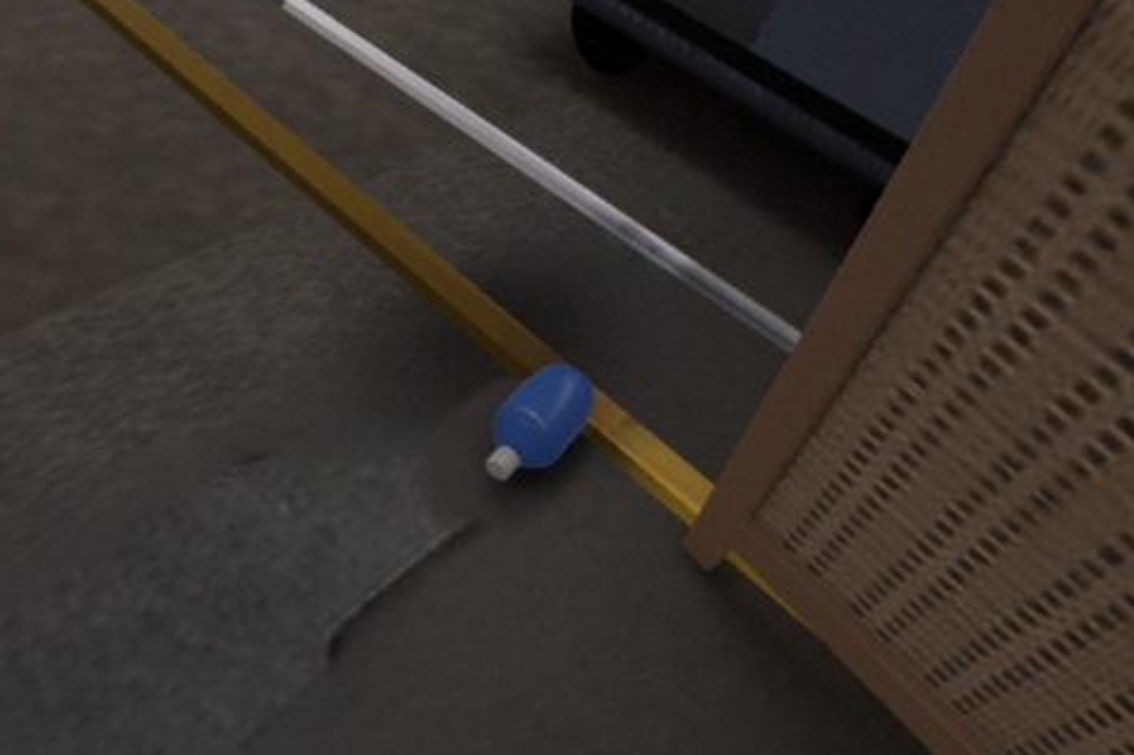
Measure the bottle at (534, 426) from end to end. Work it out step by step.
Real size ≈ 11.6 cm
Opposite edges: (492, 474), (582, 374)
Apparent size = sqrt((582 - 492)^2 + (474 - 374)^2) = 135 px
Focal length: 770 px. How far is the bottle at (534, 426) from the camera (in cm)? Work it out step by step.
Distance = focal length * real size / apparent size = 770 * 11.6 / 135 = 66.2 cm
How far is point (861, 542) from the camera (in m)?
0.510
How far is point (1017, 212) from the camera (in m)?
0.347
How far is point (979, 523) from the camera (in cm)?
43.6
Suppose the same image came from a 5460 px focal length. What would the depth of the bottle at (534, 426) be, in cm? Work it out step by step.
Distance = focal length * real size / apparent size = 5460 * 11.6 / 135 = 469.2 cm
